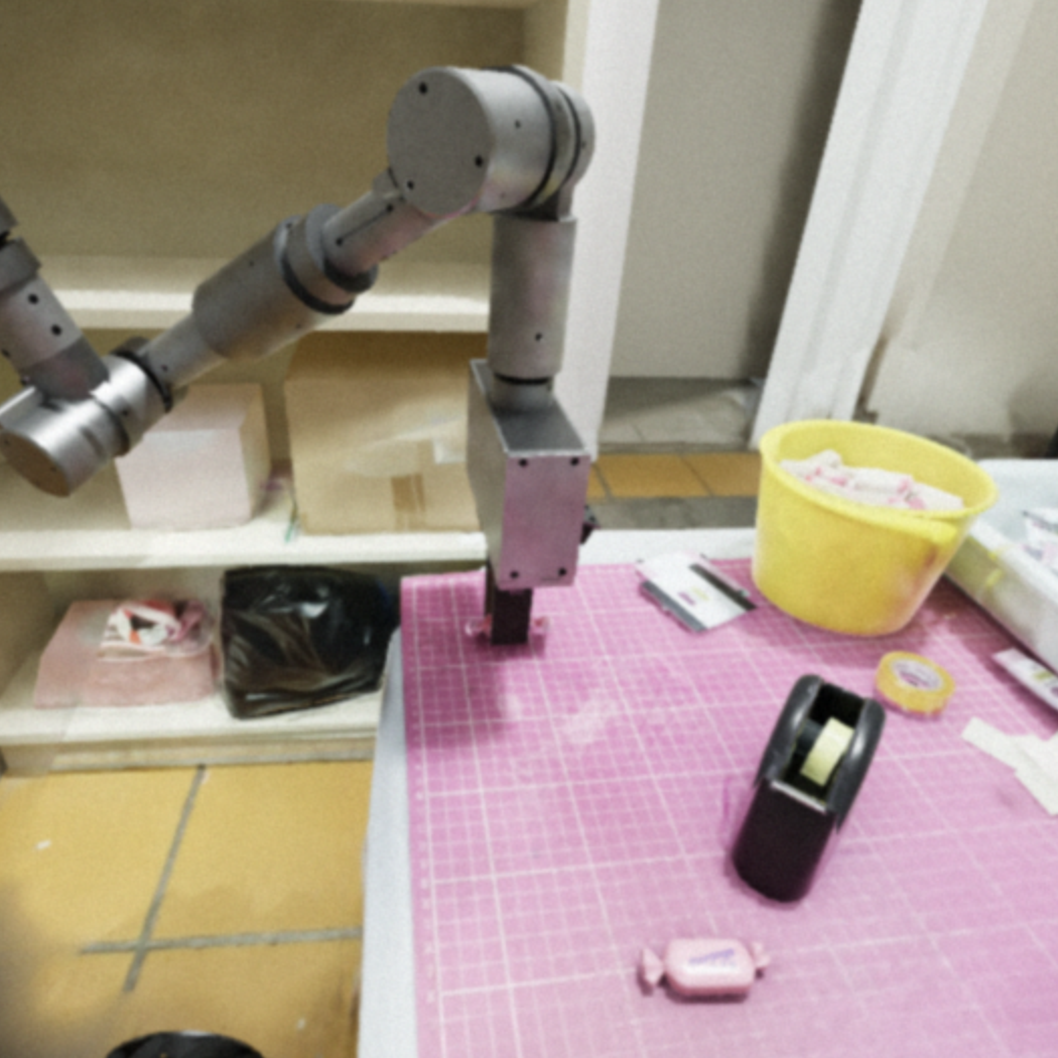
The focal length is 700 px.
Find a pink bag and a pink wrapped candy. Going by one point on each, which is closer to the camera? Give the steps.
Pink bag: at (109, 655), depth ≈ 116.7 cm
Pink wrapped candy: at (712, 964), depth ≈ 30.8 cm
Compare the depths: 30.8 < 116.7
Closer: pink wrapped candy
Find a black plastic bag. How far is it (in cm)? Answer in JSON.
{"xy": [265, 619], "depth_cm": 112.2}
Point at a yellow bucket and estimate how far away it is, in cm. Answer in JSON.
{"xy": [815, 565], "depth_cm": 50.3}
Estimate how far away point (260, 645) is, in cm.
113.9
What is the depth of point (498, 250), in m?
0.359
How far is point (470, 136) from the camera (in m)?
0.270
